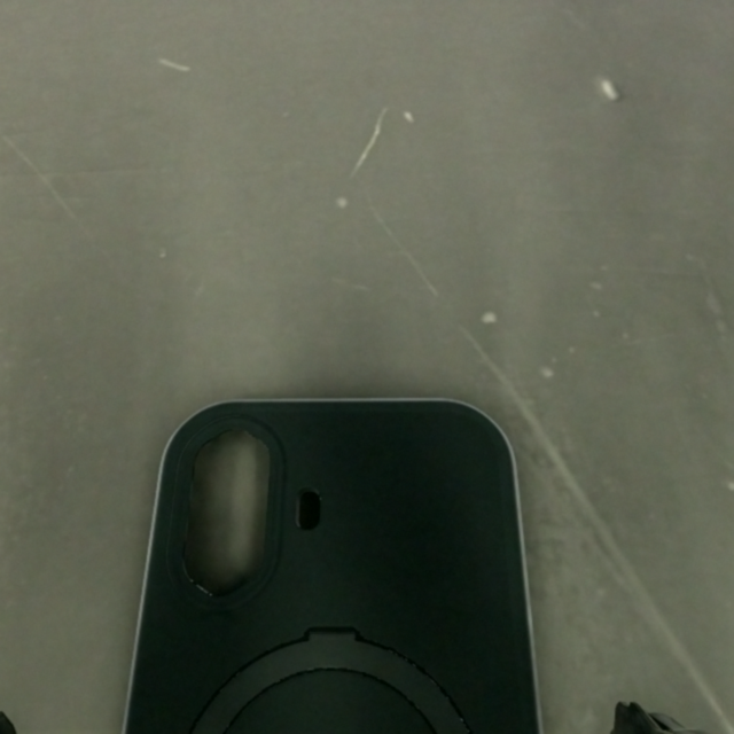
In the end effector's frame, the black phone case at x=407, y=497's up/down displacement from the approach line is 0.6 centimetres up.
Measured sideways from the fingers, the position of the black phone case is 1.6 centimetres to the right.
Aiming the tool tip at the point at x=345, y=450 without moving forward requires 0.3 centimetres to the right and 1.3 centimetres up.
To line up with the point at x=595, y=174, the gripper must shift right.
Horizontally, the point at x=112, y=224 is offset from the gripper to the left.
Moving straight along its axis, the tool tip reaches the level of the black phone case after 4.0 centimetres.
For the jaws to point directly at the point at x=595, y=174, the camera frame direction is up.
In the pointing direction, the distance still to close between the jaws and the point at x=112, y=224 is 10.7 centimetres.
